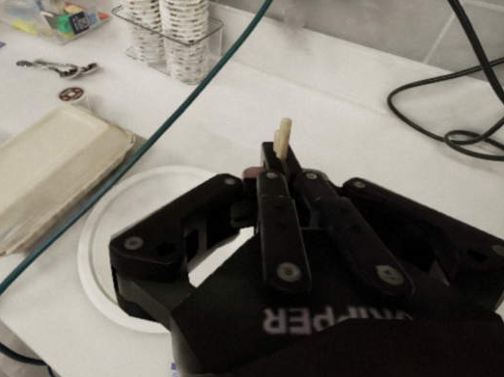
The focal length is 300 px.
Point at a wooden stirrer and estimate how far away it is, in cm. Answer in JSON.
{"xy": [280, 148], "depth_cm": 14.8}
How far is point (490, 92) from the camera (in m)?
0.463
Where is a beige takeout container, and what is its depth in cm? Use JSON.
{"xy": [14, 209], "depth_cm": 35.0}
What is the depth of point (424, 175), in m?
0.486
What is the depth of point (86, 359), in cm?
32.0
